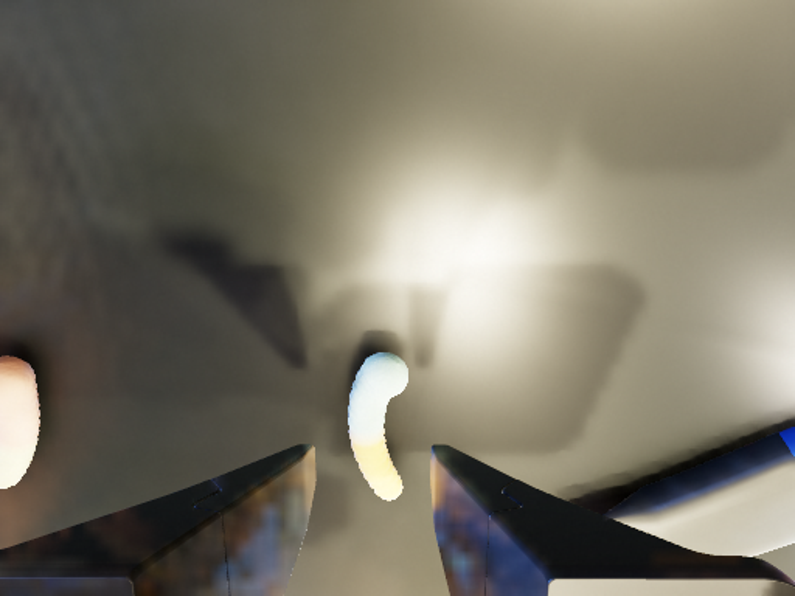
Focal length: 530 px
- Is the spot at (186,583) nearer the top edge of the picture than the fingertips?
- nope
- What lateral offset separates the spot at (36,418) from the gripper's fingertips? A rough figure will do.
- left 0.09 m
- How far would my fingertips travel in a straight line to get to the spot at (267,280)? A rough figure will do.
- 0.05 m
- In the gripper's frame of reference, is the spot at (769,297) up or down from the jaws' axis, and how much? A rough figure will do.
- up 0.04 m
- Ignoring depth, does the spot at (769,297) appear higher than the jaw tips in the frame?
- yep
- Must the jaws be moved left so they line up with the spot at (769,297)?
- nope
